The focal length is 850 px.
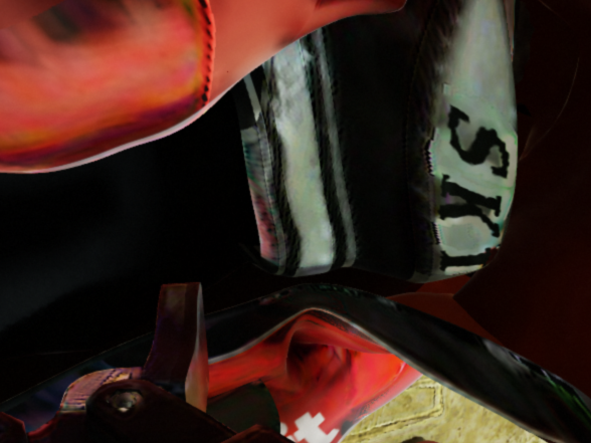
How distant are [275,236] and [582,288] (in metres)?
0.120

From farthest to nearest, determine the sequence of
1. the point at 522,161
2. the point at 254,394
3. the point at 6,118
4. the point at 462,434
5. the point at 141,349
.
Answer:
the point at 462,434 > the point at 522,161 > the point at 254,394 > the point at 141,349 > the point at 6,118

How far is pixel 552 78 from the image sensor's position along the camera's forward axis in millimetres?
413

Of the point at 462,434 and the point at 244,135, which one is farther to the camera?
the point at 462,434

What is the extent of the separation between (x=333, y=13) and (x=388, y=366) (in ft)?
0.624

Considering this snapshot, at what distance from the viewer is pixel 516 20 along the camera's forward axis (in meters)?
0.281

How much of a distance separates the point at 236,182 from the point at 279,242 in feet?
0.211

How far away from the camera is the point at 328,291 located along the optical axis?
291 mm

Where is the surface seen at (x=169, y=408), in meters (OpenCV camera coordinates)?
(-0.017, 0.025, 0.112)

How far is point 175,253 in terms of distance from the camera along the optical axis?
34.8 centimetres

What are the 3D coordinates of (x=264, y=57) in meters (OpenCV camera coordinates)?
(-0.009, -0.050, 0.262)

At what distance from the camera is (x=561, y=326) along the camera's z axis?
315mm

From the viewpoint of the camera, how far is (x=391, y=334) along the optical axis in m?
0.288

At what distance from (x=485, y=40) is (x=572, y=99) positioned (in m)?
0.152

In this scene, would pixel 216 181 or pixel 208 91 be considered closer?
pixel 208 91

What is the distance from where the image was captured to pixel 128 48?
23.5 cm

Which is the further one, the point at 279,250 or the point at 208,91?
the point at 279,250

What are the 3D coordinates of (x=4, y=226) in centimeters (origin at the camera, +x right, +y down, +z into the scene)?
(-10.8, 0.2, 31.5)

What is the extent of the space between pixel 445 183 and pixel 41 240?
155 mm

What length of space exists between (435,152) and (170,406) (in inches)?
6.58

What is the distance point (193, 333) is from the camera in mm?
138

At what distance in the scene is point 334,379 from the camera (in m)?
0.362

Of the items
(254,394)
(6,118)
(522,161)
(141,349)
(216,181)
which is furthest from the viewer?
(522,161)
